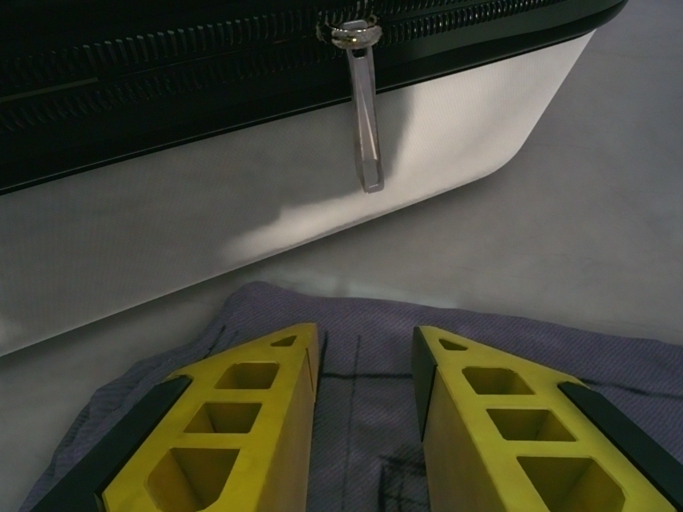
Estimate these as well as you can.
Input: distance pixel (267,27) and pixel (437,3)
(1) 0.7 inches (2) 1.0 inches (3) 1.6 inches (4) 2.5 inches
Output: (3)
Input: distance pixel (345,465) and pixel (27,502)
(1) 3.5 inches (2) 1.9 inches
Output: (1)
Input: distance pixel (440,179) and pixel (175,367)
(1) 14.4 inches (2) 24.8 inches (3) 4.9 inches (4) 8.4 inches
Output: (3)
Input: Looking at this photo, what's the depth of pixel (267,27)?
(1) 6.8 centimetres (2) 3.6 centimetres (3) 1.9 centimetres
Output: (1)
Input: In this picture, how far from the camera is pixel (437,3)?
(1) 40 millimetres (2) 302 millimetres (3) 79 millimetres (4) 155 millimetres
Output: (3)
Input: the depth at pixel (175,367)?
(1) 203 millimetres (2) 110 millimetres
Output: (2)
